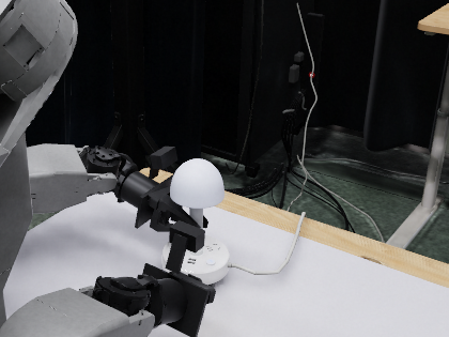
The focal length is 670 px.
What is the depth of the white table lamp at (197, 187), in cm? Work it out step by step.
Physical size ≈ 8.3 cm
Edges: (178, 167), (215, 205)
Apparent size = √((215 - 178)² + (205 - 167)²) = 53 px
Depth = focal length × physical size / apparent size = 670 × 8.3 / 53 = 104.9 cm
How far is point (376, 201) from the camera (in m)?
2.515
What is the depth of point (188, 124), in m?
2.436
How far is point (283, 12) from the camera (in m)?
2.587
